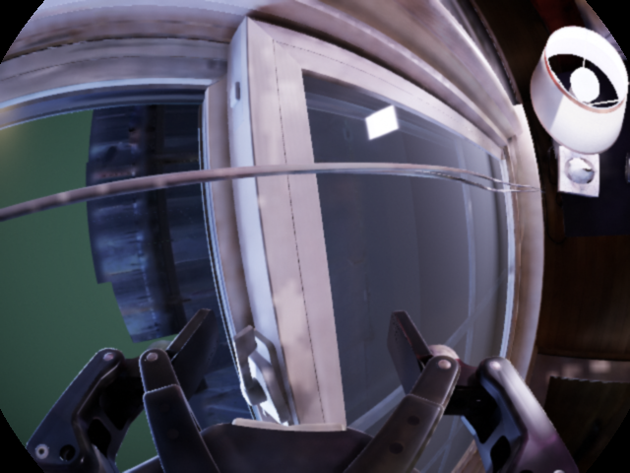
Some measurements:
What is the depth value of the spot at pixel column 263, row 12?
approximately 101 mm

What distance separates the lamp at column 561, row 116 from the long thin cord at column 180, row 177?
approximately 516 mm

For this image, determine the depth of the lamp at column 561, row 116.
approximately 231 mm

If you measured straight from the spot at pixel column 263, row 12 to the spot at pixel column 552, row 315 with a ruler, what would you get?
approximately 1648 mm

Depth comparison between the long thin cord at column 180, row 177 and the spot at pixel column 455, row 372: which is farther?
the spot at pixel column 455, row 372

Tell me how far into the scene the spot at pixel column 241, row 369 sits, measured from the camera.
approximately 106 mm

